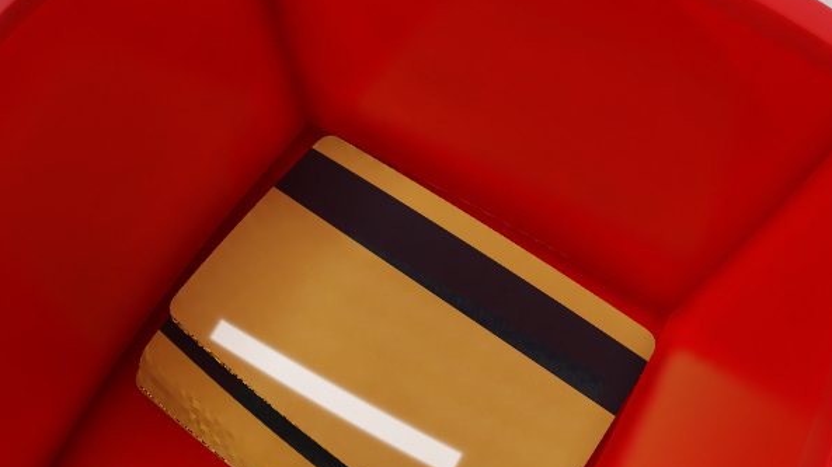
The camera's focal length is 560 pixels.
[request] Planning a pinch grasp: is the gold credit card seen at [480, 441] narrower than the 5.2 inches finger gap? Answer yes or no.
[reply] Yes
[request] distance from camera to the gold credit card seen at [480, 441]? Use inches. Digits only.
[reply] 3.8
